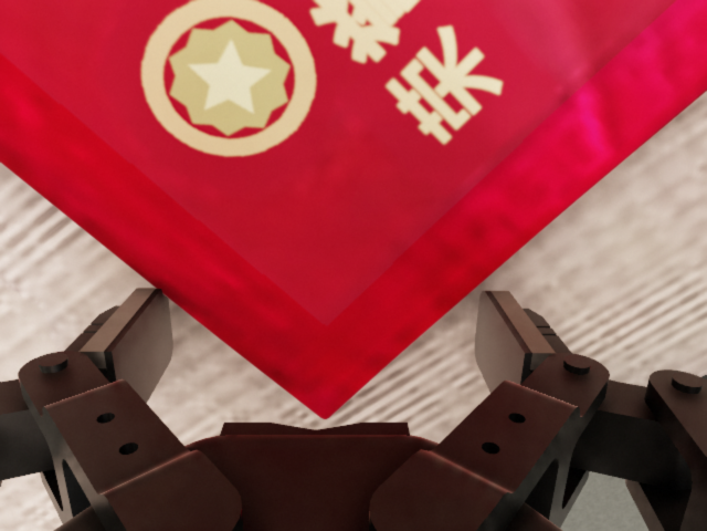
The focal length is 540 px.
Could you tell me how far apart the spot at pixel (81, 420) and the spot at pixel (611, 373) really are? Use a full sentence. The 3D distance between the spot at pixel (81, 420) and the spot at pixel (611, 373) comes to 14.8 centimeters.
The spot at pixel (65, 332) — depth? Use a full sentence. From the look of it, the spot at pixel (65, 332) is 15.9 centimeters from the camera.
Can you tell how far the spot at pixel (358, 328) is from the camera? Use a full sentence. The estimated depth of the spot at pixel (358, 328) from the camera is 14.6 centimeters.
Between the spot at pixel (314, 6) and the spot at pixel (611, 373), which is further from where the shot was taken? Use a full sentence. Seen from the camera, of the spot at pixel (611, 373) and the spot at pixel (314, 6) the further one is the spot at pixel (611, 373).
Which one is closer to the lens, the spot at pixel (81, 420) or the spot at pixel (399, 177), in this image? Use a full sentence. From the camera's viewpoint, the closer of the spot at pixel (81, 420) and the spot at pixel (399, 177) is the spot at pixel (81, 420).
